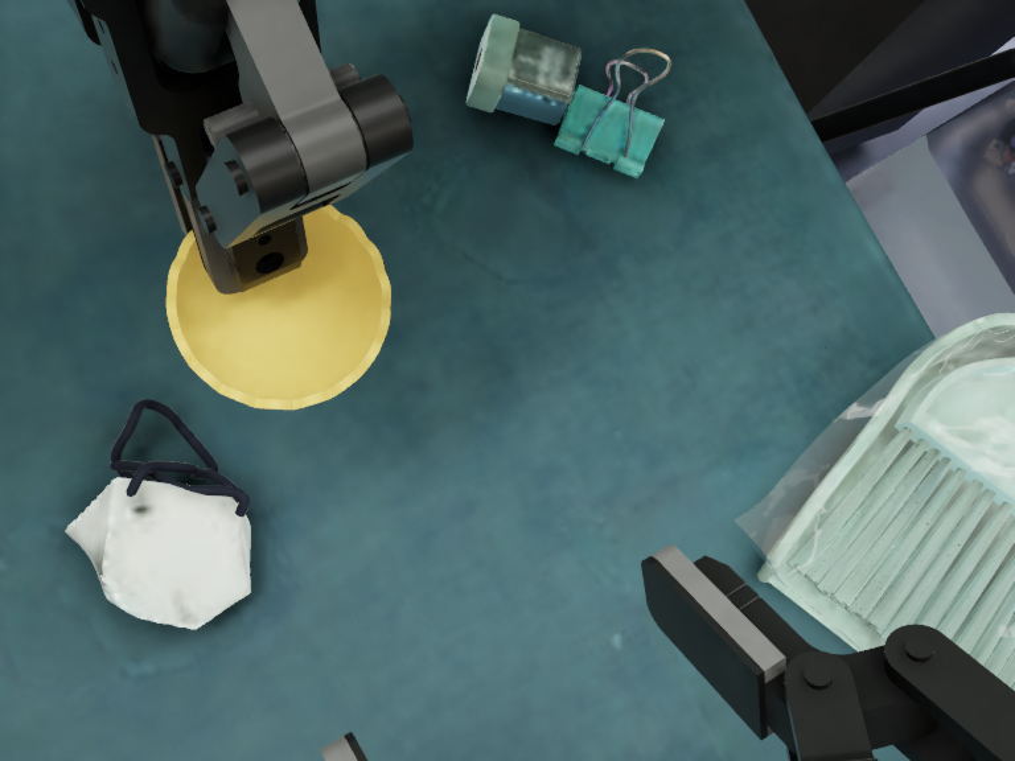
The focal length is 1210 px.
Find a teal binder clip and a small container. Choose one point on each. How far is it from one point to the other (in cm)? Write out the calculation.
Teal binder clip: at (596, 118), depth: about 40.5 cm
Small container: at (550, 91), depth: about 39.5 cm
Difference in the image plane: about 1.7 cm
Depth difference = 40.5 - 39.5 = 1.0 cm
Distance = sqrt(difference in the image plane^2 + depth difference^2) = sqrt(1.7^2 + 1.0^2) = 2.0 cm
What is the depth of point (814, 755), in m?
0.21
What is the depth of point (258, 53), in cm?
16.5
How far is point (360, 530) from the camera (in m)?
0.37
